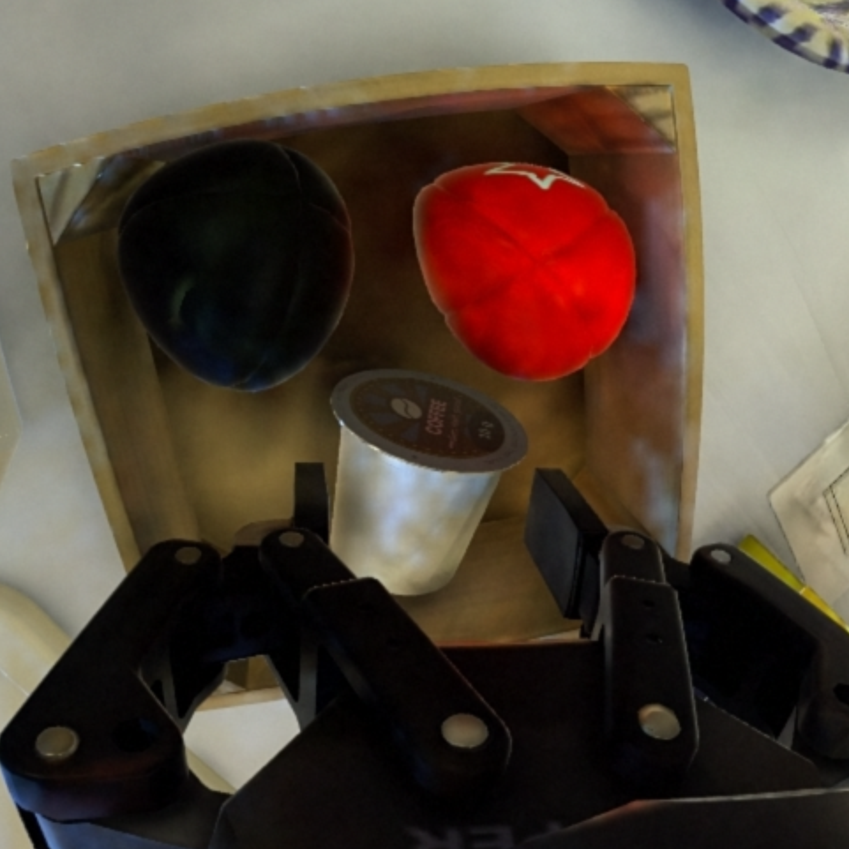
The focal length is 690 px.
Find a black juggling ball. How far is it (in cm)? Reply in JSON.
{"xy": [242, 263], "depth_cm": 12.4}
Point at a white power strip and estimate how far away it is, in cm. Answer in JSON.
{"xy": [835, 526], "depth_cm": 22.7}
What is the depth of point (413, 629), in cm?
9.3
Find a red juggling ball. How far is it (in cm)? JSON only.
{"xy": [500, 247], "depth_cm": 12.5}
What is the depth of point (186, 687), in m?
0.120
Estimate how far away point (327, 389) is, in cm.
19.1
